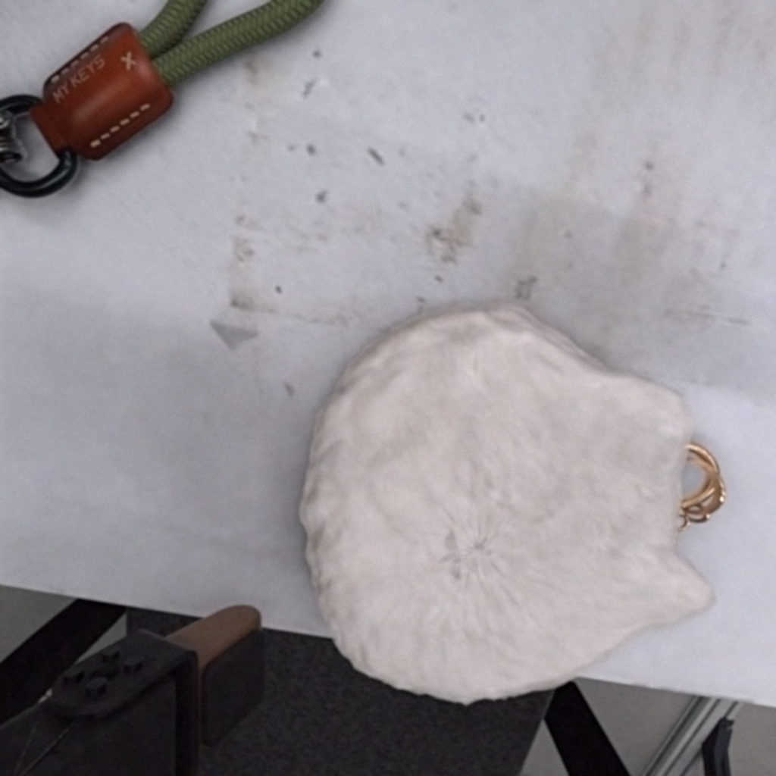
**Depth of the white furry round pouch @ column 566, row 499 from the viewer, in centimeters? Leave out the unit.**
13.6

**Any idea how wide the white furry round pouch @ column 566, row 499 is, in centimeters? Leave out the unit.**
13.1

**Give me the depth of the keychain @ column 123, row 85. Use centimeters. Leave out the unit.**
12.2

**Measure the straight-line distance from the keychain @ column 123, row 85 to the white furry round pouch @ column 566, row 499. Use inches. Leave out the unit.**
7.0

